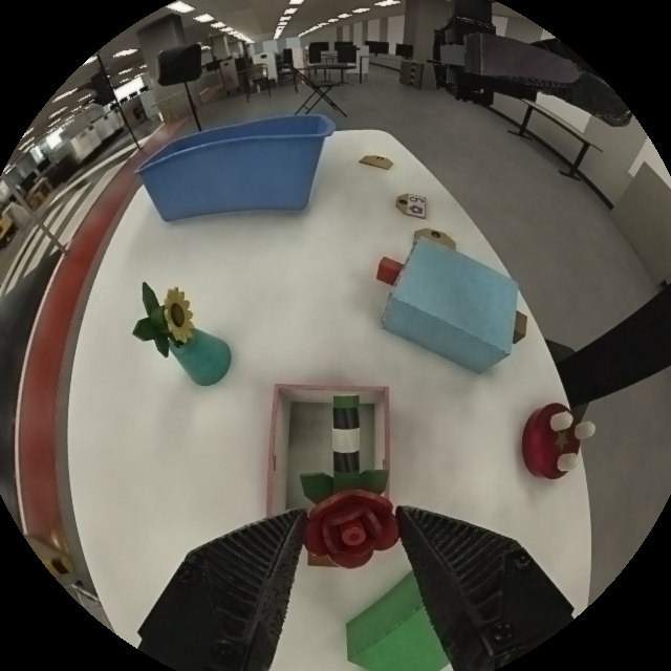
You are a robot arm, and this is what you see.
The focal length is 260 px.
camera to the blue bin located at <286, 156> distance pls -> 23.9 centimetres
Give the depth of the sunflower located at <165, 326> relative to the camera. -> 14.2 centimetres
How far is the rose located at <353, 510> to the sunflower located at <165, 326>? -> 15.1 centimetres
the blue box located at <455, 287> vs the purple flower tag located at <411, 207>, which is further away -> the purple flower tag
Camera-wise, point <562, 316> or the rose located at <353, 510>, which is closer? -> the rose located at <353, 510>
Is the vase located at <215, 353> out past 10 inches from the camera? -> no
